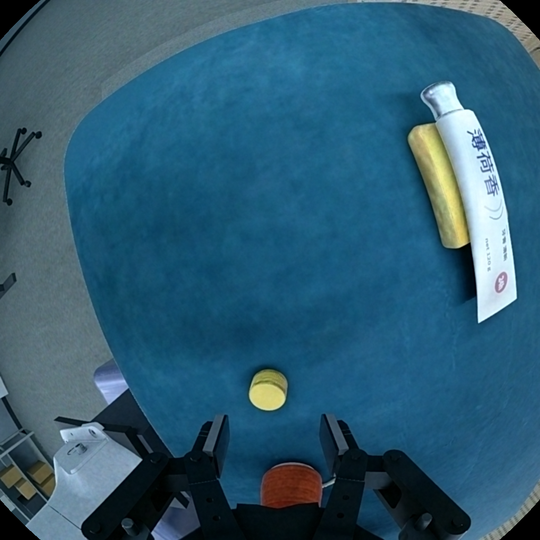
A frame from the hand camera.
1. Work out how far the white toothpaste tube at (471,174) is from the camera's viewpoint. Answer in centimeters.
11.7 cm
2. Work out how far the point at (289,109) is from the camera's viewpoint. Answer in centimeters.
16.9 cm
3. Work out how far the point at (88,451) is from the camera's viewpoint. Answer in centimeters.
19.3 cm
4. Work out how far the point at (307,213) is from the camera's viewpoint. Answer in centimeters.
17.8 cm
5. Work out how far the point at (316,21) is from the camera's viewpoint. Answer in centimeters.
15.2 cm
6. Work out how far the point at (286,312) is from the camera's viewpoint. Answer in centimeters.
18.8 cm
